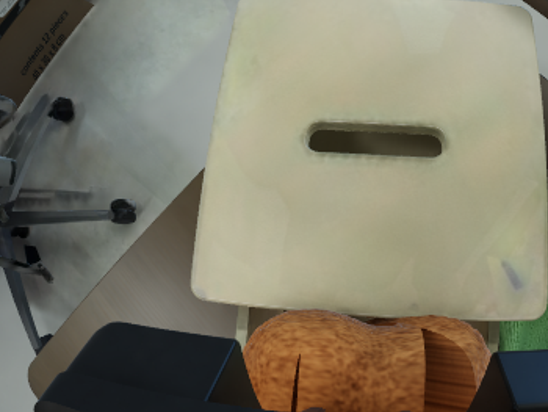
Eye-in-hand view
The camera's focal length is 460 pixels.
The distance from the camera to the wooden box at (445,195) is 17.6 centimetres.
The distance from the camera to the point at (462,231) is 17.1 centimetres.
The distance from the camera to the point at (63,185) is 119.6 centimetres.
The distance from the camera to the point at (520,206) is 16.8 centimetres.
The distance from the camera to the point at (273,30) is 20.7 centimetres.
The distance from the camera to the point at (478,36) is 18.6 centimetres.
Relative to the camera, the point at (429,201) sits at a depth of 17.7 centimetres.
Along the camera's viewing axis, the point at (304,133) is 19.3 centimetres out.
